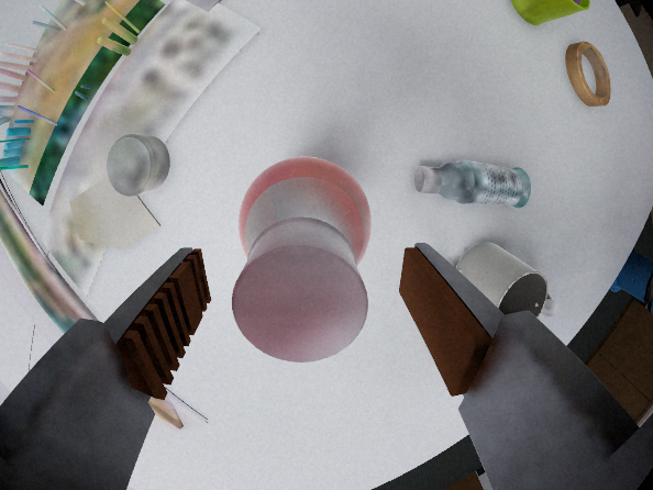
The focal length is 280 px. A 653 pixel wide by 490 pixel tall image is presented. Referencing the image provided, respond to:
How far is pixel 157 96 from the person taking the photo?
0.728 ft

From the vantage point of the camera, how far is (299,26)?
8.48 inches

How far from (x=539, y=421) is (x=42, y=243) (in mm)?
503

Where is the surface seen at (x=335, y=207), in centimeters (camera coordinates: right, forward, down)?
(0.3, 9.8, -1.3)

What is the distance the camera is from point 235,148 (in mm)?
250

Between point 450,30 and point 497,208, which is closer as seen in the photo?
point 450,30

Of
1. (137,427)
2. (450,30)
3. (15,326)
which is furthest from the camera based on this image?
(15,326)

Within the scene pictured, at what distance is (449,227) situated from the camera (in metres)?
0.288

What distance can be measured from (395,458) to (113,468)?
588 millimetres

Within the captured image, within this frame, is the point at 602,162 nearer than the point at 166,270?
No

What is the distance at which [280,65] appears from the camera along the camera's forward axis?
0.227 metres

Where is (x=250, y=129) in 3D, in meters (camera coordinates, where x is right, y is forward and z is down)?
(-0.073, 0.245, -0.112)

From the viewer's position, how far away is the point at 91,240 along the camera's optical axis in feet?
0.843

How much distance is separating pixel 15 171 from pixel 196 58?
32.9 cm

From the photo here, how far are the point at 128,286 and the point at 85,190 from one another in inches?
5.22

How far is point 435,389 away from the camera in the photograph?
36.7 cm

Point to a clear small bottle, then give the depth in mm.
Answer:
[513, 193], 240 mm

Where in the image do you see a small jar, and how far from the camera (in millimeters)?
(136,162), 205 millimeters

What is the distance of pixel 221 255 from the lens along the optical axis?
28.1cm

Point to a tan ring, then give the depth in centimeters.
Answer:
(574, 63), 21.1 centimeters

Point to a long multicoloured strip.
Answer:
[41, 275]
